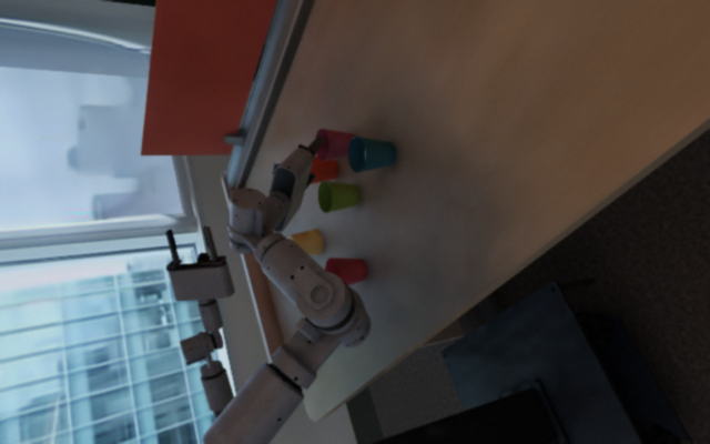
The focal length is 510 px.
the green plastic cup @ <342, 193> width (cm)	6.5
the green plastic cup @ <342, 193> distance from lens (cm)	119.0
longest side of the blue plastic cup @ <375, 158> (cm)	10.3
